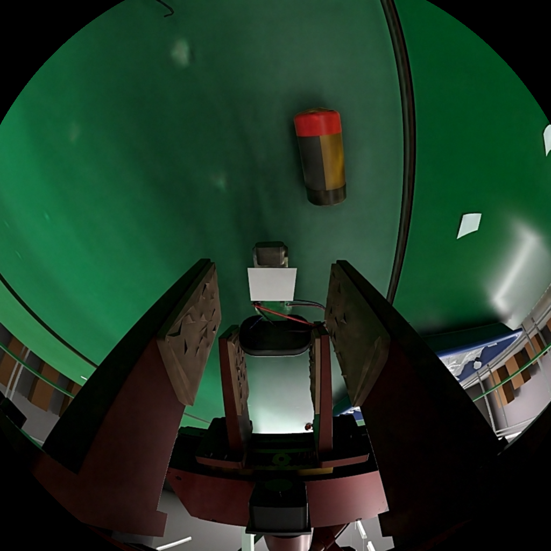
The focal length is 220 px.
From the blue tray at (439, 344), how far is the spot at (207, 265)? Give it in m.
Approximately 0.215 m

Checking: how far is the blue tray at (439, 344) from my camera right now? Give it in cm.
Approximately 16.0 cm

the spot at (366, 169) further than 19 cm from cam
No

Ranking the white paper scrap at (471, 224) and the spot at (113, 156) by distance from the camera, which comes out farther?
The white paper scrap at (471, 224)

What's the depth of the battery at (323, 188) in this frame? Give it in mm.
Approximately 71 mm

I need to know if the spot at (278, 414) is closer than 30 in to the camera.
Yes

